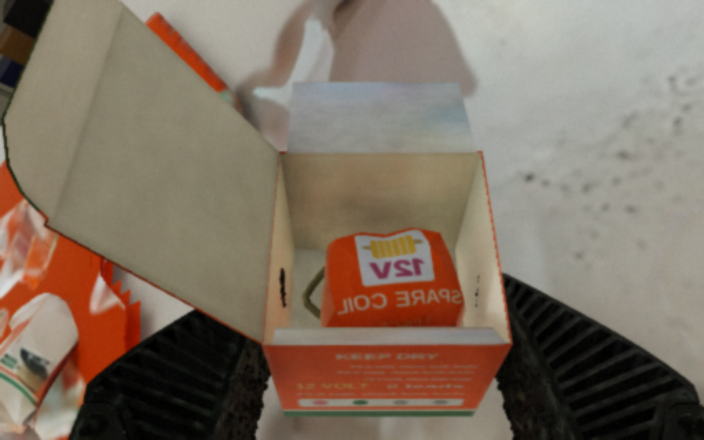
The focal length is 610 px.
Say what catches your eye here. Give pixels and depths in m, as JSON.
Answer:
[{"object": "half folded carton", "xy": [33, 358], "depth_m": 0.375}]

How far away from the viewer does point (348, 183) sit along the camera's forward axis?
0.152 m

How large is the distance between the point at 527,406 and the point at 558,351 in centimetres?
1.3

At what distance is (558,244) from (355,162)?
87 mm

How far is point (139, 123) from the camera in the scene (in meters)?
0.103

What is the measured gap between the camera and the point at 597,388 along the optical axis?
0.360 feet

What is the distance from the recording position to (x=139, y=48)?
0.109m

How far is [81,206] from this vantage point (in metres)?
0.088

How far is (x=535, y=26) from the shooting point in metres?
0.237

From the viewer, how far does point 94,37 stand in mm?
98

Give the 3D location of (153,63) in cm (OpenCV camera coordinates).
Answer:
(-3.6, -2.8, 11.1)

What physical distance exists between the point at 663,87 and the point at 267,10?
0.897 feet

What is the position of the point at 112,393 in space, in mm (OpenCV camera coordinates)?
(-43, 31, 109)

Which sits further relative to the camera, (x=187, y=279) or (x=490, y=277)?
(x=490, y=277)

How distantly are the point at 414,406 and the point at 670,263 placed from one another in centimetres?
8.5

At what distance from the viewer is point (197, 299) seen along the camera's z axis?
4.07 inches

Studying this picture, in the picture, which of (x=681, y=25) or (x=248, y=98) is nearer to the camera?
(x=681, y=25)

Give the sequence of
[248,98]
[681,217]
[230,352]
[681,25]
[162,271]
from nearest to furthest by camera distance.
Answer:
[162,271] → [230,352] → [681,217] → [681,25] → [248,98]
